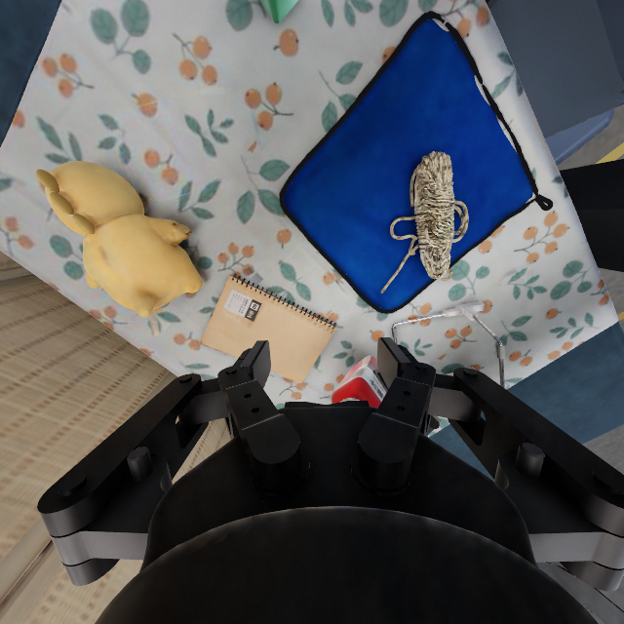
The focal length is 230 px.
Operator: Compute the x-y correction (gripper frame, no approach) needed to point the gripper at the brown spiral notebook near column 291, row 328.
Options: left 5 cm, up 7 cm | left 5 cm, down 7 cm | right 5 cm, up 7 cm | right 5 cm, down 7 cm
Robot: left 5 cm, down 7 cm
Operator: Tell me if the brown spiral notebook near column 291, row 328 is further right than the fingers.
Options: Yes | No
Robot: No
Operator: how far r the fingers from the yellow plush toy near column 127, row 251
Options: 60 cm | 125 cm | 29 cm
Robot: 29 cm
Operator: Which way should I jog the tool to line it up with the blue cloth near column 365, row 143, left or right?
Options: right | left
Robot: right
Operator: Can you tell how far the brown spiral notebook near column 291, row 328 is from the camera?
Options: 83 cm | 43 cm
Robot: 43 cm
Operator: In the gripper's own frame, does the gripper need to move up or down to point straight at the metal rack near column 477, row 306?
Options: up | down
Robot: down
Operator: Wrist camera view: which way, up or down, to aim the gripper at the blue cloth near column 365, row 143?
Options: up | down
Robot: up
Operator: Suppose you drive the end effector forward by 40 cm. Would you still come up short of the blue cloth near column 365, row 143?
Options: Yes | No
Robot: No
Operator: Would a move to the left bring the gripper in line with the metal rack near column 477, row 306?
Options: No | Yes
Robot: No
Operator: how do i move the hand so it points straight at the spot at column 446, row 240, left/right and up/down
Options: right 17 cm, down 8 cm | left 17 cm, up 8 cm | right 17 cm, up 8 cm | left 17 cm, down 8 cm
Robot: right 17 cm, up 8 cm
